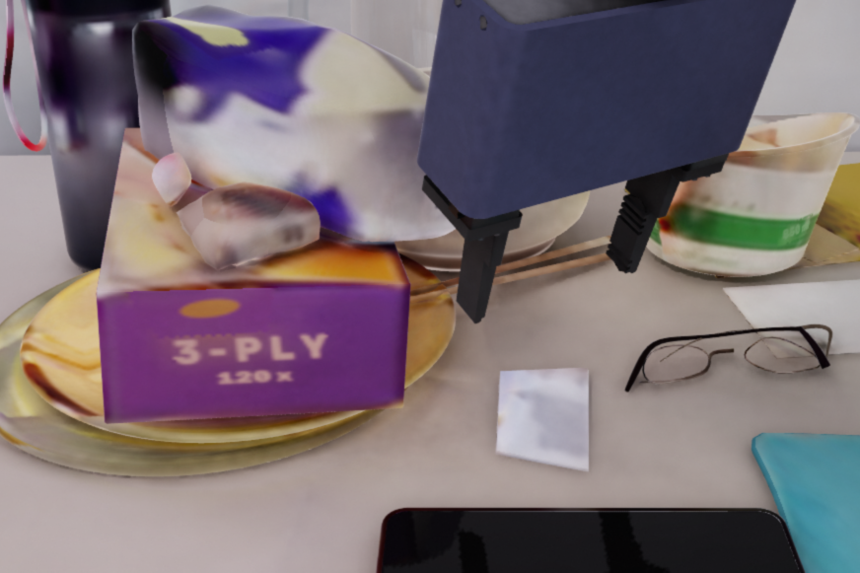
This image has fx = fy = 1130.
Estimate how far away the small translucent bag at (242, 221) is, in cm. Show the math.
Physical size ~ 5.8 cm
Endpoints: (190, 237), (311, 202)
Size in pixels = sqrt((311 - 190)**2 + (237 - 202)**2) = 126 px
Depth = focal length * physical size / size in pixels = 1130 * 5.8 / 126 = 52.0 cm
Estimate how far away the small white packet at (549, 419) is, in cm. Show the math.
Physical size ~ 4.5 cm
Endpoints: (497, 419), (588, 419)
Size in pixels = 588 - 497 = 91 px
Depth = focal length * physical size / size in pixels = 1130 * 4.5 / 91 = 55.9 cm
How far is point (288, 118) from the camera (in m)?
0.55
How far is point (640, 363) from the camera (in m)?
0.60
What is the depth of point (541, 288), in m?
0.70
